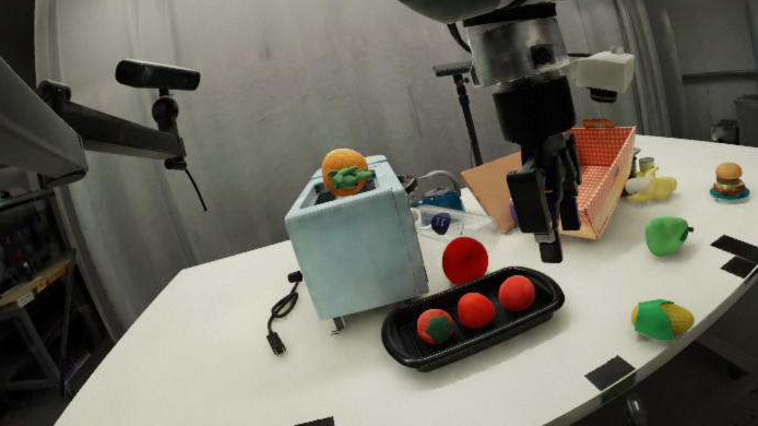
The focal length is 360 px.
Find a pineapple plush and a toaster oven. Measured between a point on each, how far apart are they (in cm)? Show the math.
Pineapple plush: pixel (347, 177), depth ≈ 54.8 cm
Toaster oven: pixel (382, 265), depth ≈ 51.9 cm
Gap in the image plane ≈ 14.2 cm
Depth gap = 54.8 - 51.9 = 2.9 cm
Total distance = √(gap in the image plane² + depth gap²) = √(14.2² + 2.9²) = 14.5 cm
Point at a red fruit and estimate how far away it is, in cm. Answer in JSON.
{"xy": [472, 303], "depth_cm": 44.8}
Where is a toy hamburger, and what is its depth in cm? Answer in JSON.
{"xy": [732, 187], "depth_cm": 54.3}
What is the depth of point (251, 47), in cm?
133.3
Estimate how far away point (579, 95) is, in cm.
190.0
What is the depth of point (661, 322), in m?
0.314
